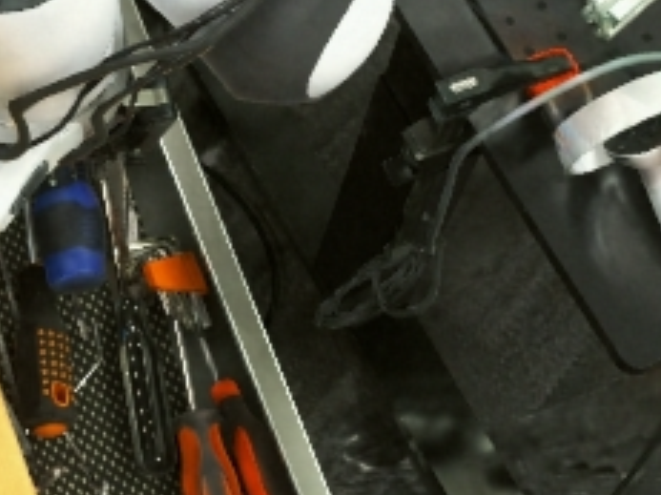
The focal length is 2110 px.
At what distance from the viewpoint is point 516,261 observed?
7.044 feet

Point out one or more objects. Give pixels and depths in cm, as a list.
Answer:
- hand controller (639, 110): 128.0 cm

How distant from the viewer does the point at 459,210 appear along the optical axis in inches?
85.07

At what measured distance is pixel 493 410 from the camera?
6.832ft

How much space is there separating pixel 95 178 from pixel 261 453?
0.19 m

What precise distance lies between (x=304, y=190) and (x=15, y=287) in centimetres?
85.2

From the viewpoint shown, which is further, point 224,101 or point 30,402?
point 224,101

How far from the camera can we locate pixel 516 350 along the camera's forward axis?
2110 mm

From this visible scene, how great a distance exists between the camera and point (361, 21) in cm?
94.4

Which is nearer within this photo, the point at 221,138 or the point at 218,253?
the point at 218,253

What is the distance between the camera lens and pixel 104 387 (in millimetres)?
1242

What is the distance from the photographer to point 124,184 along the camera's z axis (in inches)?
50.57

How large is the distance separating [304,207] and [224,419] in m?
0.85

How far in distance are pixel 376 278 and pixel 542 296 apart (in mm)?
549

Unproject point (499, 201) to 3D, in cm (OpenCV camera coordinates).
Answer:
(17.3, -4.7, 217.0)

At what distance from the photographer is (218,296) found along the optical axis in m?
1.22

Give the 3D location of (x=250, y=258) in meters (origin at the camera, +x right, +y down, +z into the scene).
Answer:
(-0.080, 0.011, 2.110)

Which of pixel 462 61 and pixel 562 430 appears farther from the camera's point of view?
pixel 562 430
